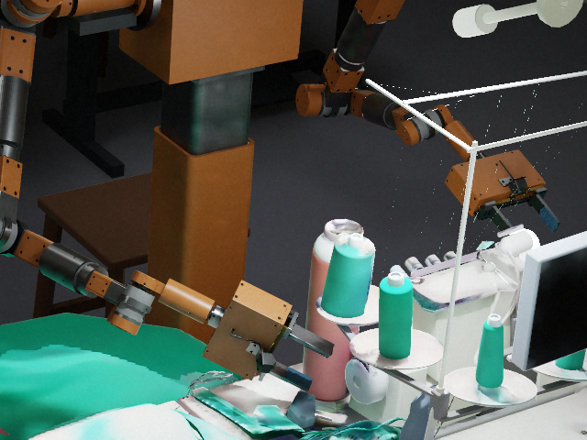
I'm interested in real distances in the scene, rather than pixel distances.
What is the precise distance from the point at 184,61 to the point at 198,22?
0.073 metres

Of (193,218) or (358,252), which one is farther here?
(193,218)

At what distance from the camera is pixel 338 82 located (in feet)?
13.232

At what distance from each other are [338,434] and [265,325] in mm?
199

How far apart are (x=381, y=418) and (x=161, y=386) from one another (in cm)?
49.0

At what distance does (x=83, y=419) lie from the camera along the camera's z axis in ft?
9.884

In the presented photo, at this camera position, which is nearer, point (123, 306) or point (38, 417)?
point (123, 306)

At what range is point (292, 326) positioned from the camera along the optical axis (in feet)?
10.496

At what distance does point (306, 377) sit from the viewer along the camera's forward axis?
3301mm

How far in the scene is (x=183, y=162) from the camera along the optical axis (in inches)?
148.22

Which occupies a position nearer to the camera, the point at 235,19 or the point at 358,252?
the point at 358,252

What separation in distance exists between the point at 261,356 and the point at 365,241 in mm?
291

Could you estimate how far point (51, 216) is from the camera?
4.477m

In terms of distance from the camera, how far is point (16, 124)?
11.300ft

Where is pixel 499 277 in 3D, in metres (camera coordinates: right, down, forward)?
(0.322, 0.090, 3.308)

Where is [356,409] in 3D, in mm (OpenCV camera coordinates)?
(99, 299, 3339)

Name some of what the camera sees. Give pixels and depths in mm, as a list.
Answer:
- thread stand [422,355]: 2983 mm
- green tapered cylinder [493,330]: 2908 mm
- green fabric strip [272,423]: 3274 mm

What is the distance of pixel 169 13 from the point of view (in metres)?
3.569
